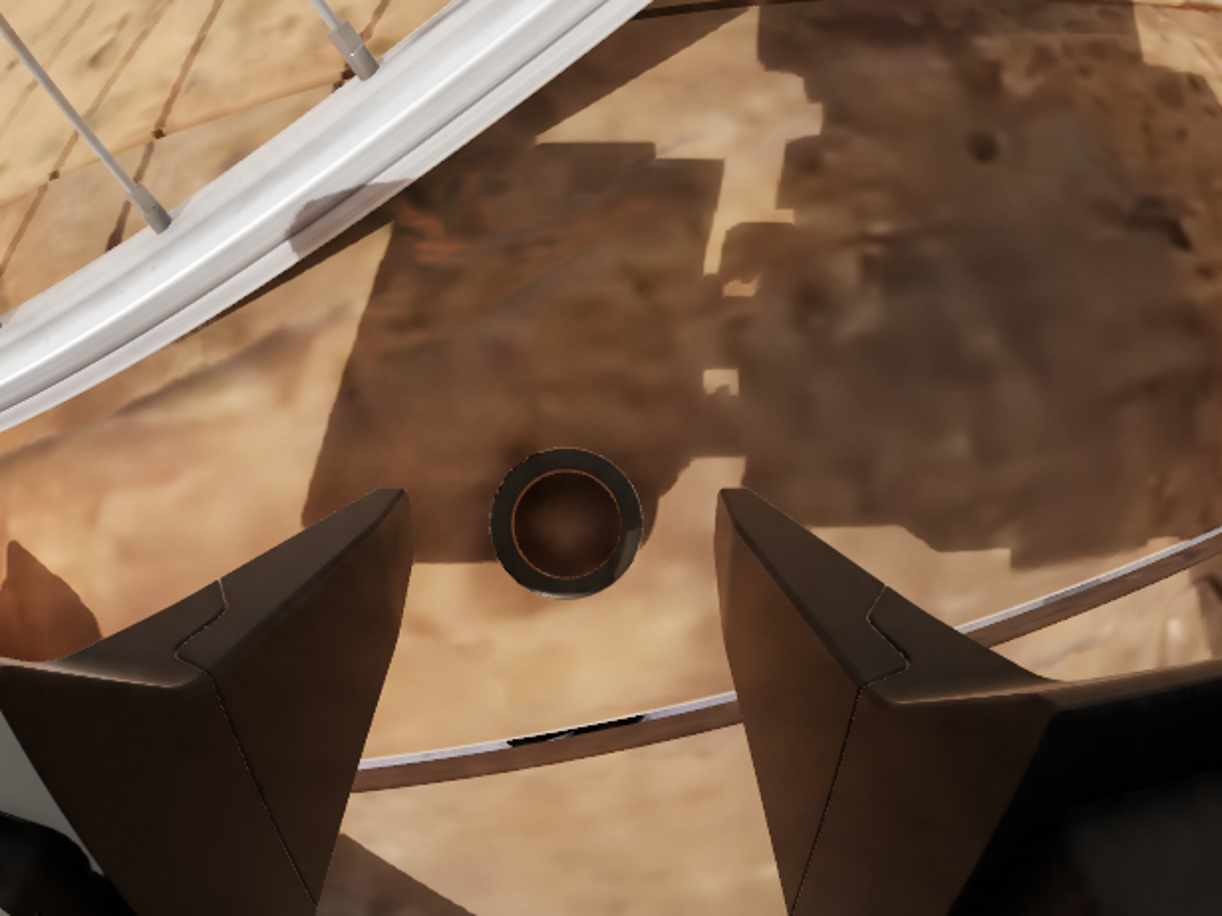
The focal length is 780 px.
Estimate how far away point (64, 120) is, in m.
0.154
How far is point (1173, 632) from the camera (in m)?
0.132
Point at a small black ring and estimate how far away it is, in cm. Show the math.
Location: (513, 487)
Edge pixels: (512, 470), (619, 578)
Apparent size = √((619 − 512)² + (578 − 470)²) = 152 px
Actual size ≈ 2.6 cm
Depth = focal length × actual size / apparent size = 780 × 2.6 / 152 = 13.3 cm
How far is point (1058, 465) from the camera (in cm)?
13.9
